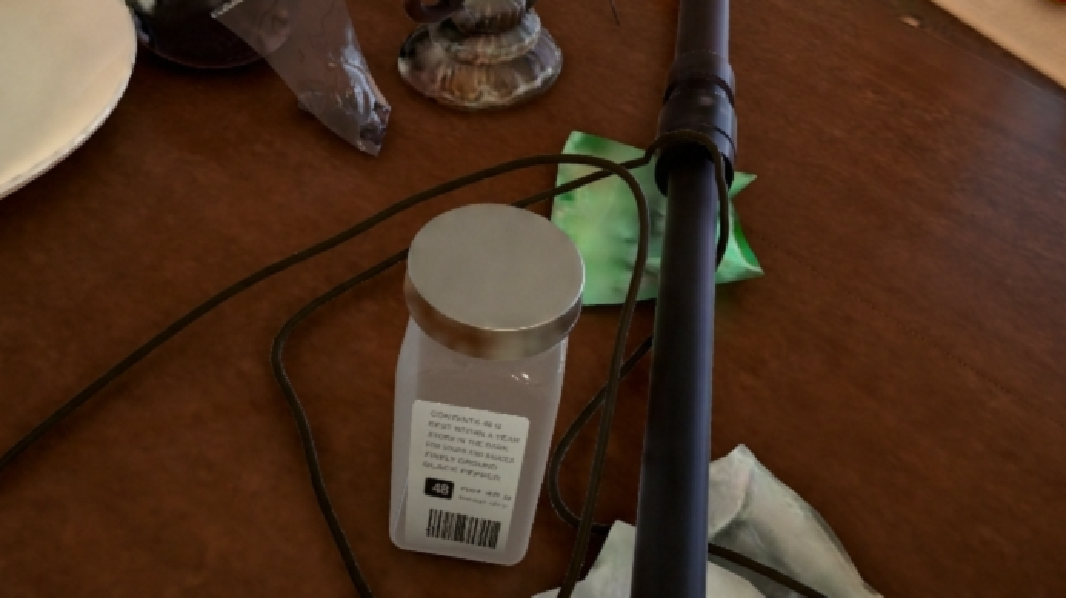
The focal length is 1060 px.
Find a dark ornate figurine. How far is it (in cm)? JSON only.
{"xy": [503, 43], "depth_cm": 48.0}
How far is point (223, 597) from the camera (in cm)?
30.5
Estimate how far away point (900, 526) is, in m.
0.356
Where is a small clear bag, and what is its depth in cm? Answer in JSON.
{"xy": [319, 56], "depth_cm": 43.7}
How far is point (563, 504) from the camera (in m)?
0.330
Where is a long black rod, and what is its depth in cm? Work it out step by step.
Pixel: (683, 345)
Edge pixels: (650, 367), (712, 371)
Apparent span = sqrt((712 - 650)^2 + (371 - 367)^2) = 62 px
True span ≈ 1.9 cm
Depth = focal length * true span / apparent span = 1060 * 1.9 / 62 = 32.5 cm
